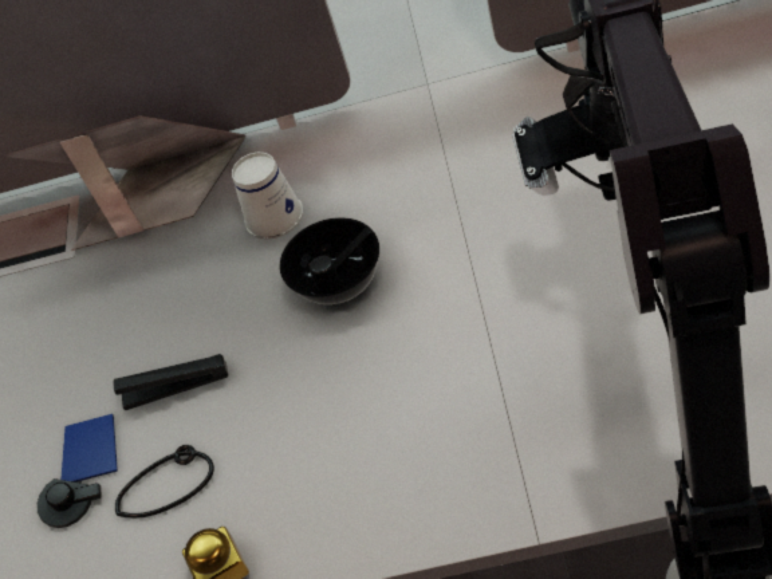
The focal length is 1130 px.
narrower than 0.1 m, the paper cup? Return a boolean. True
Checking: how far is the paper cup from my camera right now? 1.38 m
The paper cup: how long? 0.11 m
